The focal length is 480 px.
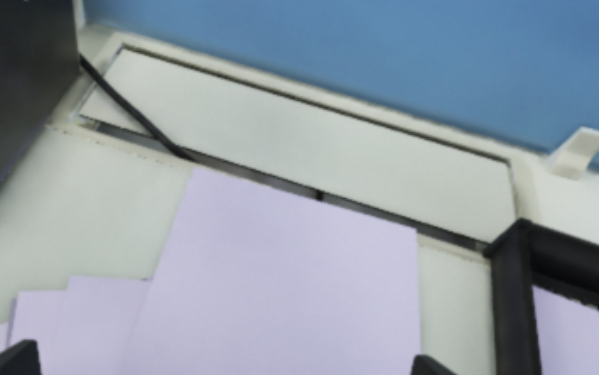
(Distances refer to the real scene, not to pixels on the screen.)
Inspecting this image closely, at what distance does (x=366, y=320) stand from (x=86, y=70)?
0.350 m

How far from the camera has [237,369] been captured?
33.5cm

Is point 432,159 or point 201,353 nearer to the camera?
point 201,353

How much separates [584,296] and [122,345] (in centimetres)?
39.1

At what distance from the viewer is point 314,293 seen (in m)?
0.390

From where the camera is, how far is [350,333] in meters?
0.379

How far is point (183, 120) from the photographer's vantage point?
1.524 feet

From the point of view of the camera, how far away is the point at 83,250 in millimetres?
357

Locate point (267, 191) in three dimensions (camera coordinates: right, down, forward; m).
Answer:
(-0.032, 0.003, 0.439)

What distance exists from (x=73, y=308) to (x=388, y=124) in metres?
0.375

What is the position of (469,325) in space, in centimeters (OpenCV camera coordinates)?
(13.2, 11.0, 42.2)

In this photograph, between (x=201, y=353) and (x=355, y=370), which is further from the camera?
(x=355, y=370)

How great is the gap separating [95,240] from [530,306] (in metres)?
0.329

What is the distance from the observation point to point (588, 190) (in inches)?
22.16

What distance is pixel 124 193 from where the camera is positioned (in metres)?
0.398

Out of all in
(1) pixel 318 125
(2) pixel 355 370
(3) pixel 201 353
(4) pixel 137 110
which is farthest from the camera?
(1) pixel 318 125

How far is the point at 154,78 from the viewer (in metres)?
0.489
